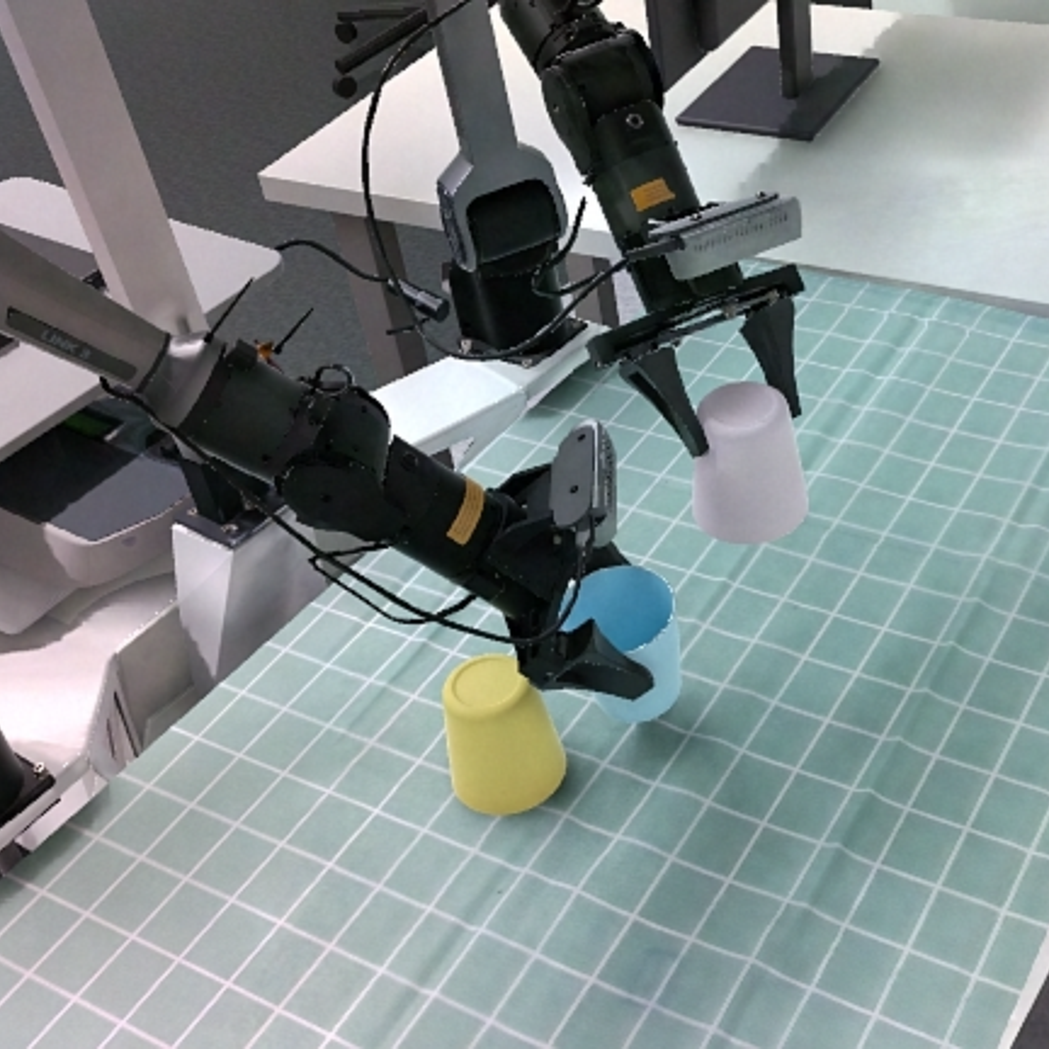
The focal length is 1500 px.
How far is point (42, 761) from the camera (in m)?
0.988
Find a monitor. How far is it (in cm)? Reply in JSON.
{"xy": [792, 83], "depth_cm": 169.2}
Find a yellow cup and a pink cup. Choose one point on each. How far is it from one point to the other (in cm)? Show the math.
Yellow cup: at (491, 734), depth ≈ 91.9 cm
Pink cup: at (763, 465), depth ≈ 91.9 cm
Gap across the image ≈ 23.5 cm
Depth gap = 91.9 − 91.9 = 0.0 cm
Total distance = √(gap across the image² + depth gap²) = √(23.5² + 0.0²) = 23.5 cm
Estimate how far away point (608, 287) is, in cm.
231.9
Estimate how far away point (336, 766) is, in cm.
100.3
